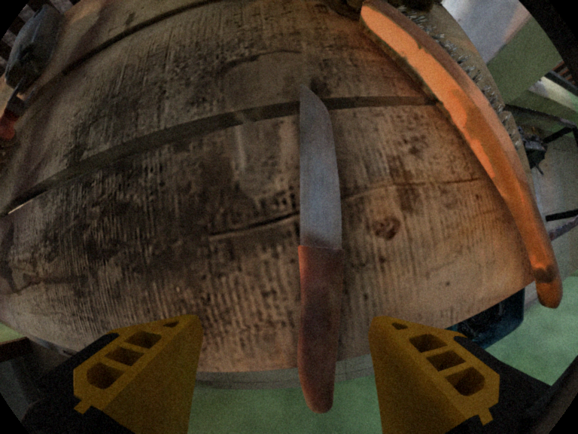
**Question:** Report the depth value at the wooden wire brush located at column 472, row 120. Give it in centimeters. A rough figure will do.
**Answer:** Around 10 cm

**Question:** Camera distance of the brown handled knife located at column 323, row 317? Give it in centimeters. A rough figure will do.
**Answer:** Around 10 cm

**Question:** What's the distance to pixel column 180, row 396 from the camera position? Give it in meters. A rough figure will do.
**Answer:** Around 0.06 m

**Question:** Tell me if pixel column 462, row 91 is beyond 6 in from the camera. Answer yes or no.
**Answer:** No

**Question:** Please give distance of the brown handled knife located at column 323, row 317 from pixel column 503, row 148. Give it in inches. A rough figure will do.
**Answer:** Around 5 in

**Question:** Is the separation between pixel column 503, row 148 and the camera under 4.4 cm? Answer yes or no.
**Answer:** No

